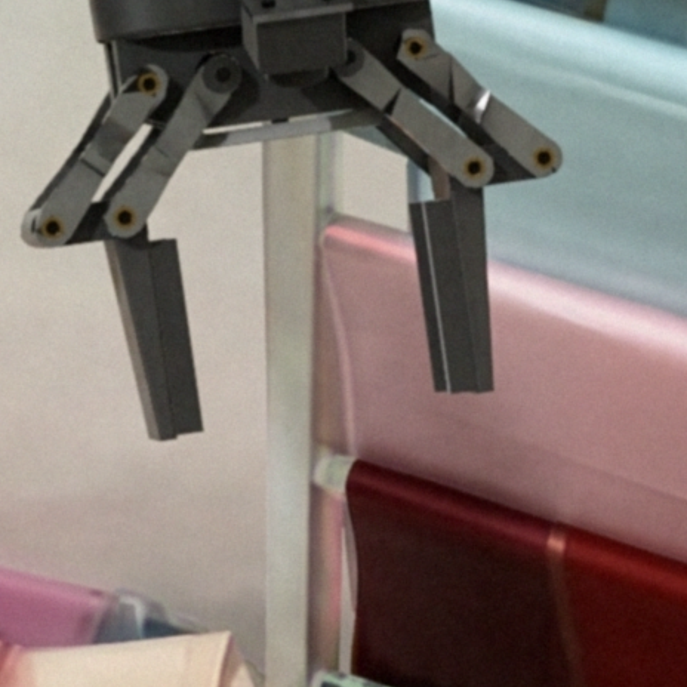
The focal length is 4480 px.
### The white rack at (289, 311) or the point at (348, 57), which one's closer? Tell me briefly.
Closer: the point at (348, 57)

### The point at (557, 187) or the point at (30, 664), which one's closer? Tell me briefly.
Closer: the point at (557, 187)

### The point at (323, 147) or the point at (421, 213), which one's closer? Tell me briefly.
Closer: the point at (421, 213)

